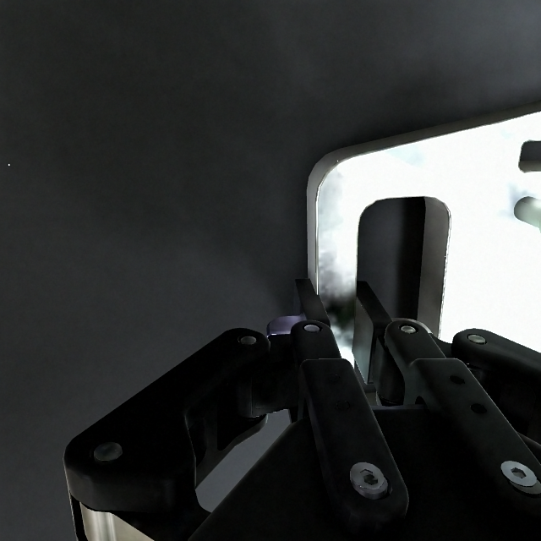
From the viewpoint of this photo, the spot at (213, 125) is 0.154 m away.
As the crow flies, the spot at (227, 433) to the spot at (512, 453) is 0.068 m.
The front-to-back separation from the spot at (297, 373) back to the spot at (379, 182) is 0.031 m.
The camera sees the spot at (339, 5) at a depth of 0.143 m.
The 3D distance between the spot at (137, 304) and the spot at (297, 373) comes to 0.087 m.
